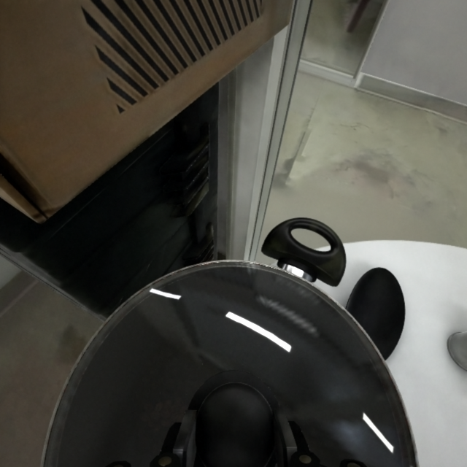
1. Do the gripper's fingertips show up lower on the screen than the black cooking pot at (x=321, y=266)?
yes
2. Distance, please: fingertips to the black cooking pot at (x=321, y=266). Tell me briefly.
roughly 14.9 centimetres
